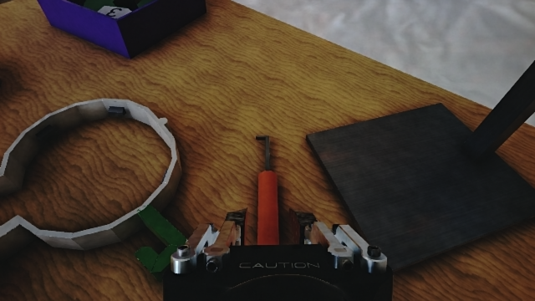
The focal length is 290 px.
L/R of the rack at (426, 196) w.r.t. gripper: Right.
L/R of the case at (73, 16) w.r.t. gripper: Left.
L/R of pixel (528, 165) w.r.t. gripper: Right.
L/R of pixel (308, 155) w.r.t. gripper: Right.
L/R of pixel (252, 73) w.r.t. gripper: Left.
